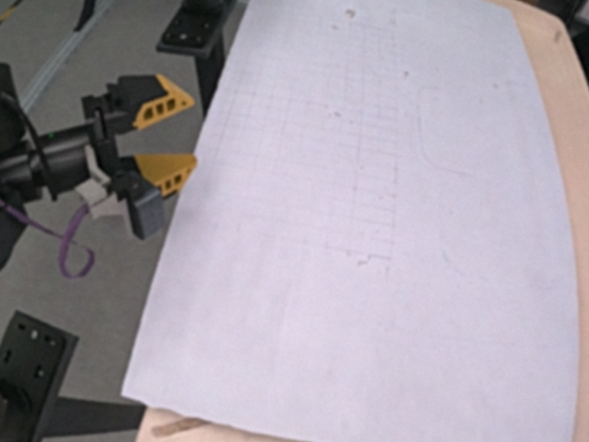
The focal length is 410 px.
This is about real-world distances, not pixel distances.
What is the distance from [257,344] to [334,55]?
417 millimetres

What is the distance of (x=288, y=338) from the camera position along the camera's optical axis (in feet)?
1.280

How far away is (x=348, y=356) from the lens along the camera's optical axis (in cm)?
38.7

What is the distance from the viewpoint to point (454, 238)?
45.5 cm

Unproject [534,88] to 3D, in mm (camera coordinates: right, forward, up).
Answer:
(409, 594, 216)

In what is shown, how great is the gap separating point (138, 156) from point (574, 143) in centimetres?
65.9

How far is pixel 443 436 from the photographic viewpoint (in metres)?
0.358

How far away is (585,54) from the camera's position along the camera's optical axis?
1.306 m

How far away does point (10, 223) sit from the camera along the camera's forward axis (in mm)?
258

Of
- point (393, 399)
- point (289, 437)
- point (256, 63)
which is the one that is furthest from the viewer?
point (256, 63)

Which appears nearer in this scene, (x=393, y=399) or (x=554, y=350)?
(x=393, y=399)

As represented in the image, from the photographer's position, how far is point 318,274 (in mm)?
422

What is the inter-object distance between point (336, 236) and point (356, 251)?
0.090 ft

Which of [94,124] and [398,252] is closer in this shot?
[94,124]

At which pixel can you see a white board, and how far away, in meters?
(405, 183), 0.482 meters

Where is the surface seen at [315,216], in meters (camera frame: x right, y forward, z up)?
(0.023, 0.451, 0.005)

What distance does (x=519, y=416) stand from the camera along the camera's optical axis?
370 millimetres

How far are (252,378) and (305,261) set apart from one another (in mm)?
131
